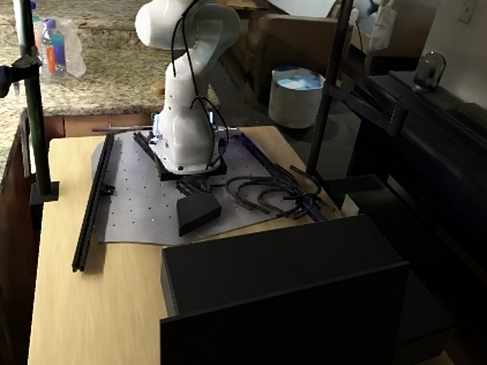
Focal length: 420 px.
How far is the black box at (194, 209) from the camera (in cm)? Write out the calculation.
Actual size ≈ 10.8 cm
Opposite edges: (176, 219), (216, 199)
Size in the image = √((216 - 176)² + (219 - 199)²) = 45 px
Distance = focal length × actual size / size in the image = 420 × 10.8 / 45 = 100.8 cm
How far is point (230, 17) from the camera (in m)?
1.030
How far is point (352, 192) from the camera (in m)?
1.824
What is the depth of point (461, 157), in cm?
166.7
